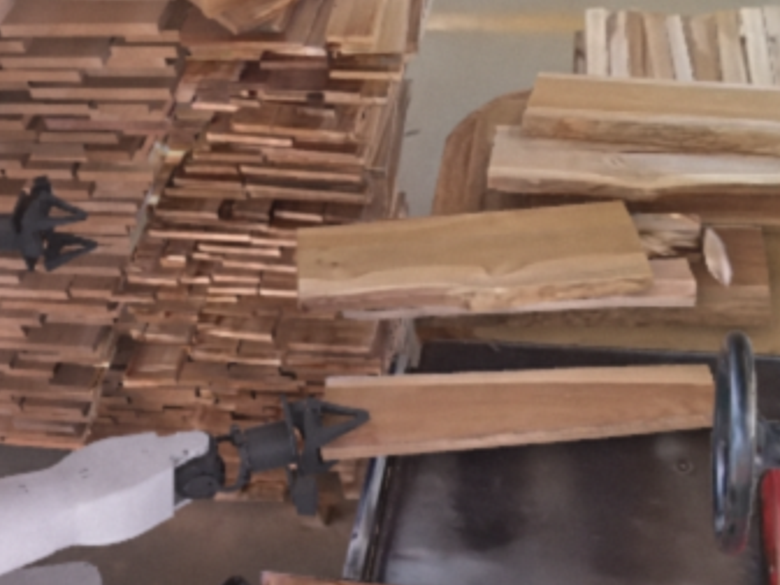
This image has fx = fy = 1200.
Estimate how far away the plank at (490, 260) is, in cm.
164.0
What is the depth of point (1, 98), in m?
1.866
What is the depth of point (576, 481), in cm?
143.1
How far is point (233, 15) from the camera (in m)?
1.613
